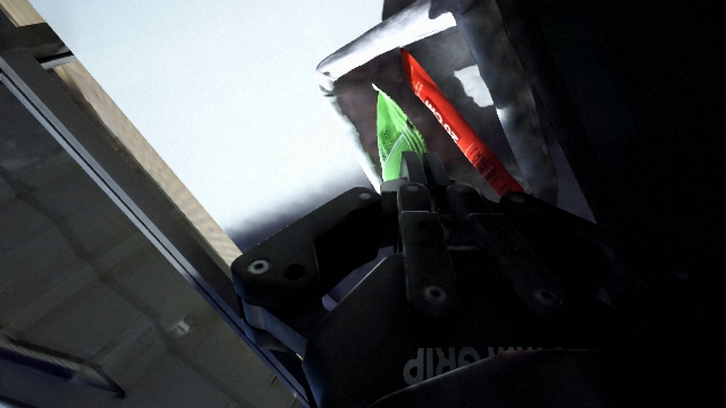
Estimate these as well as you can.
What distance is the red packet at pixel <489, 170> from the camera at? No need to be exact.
0.26 meters
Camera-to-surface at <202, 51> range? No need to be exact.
0.45 meters
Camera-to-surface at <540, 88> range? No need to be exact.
0.30 meters
